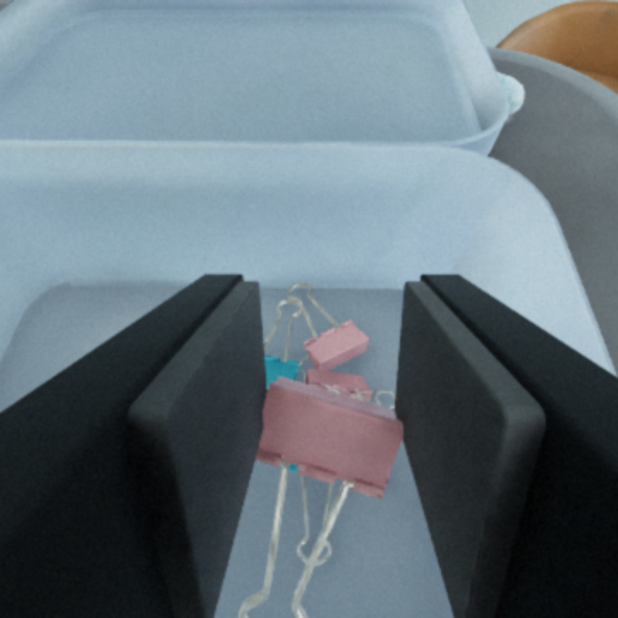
In the gripper's forward direction, the gap from the tips to the teal binder clip at (278,368) measures 0.074 m.
The side offset from the fingertips to the teal binder clip at (278,368) works out to 0.022 m to the left.
In the wrist camera image, the vertical offset of the teal binder clip at (278,368) from the gripper's pointing line is 0.047 m down.
